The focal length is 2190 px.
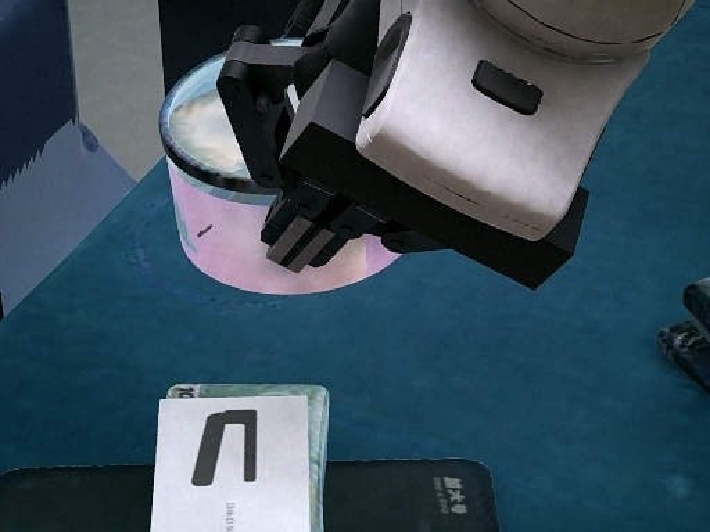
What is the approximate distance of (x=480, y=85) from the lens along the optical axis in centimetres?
63.1

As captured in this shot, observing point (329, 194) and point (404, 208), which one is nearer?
point (404, 208)

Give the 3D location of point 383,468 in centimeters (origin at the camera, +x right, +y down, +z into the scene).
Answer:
(1.3, 9.3, 99.7)

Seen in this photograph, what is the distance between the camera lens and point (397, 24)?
64.2 centimetres

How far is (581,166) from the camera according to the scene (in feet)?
2.097

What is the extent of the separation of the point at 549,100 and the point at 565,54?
15 mm

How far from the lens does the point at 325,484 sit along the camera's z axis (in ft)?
3.245

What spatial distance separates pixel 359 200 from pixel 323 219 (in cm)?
13.5

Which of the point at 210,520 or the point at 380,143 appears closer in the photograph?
the point at 380,143

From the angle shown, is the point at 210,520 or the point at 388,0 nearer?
the point at 388,0

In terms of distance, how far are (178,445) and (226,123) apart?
0.128m

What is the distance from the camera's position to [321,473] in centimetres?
93.7

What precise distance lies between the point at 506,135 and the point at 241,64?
141mm

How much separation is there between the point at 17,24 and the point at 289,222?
1.908 ft

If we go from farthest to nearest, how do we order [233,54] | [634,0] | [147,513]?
[147,513], [233,54], [634,0]

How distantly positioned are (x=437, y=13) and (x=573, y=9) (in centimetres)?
3.9

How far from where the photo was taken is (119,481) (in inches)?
39.05

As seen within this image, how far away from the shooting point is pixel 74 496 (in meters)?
0.984

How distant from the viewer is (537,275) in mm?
672

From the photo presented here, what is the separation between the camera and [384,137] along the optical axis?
2.048 ft

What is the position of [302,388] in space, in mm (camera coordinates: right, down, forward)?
(-23, 55, 977)

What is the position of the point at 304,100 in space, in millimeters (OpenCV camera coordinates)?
(-15, -50, 666)

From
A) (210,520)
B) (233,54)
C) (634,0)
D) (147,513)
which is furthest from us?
(147,513)
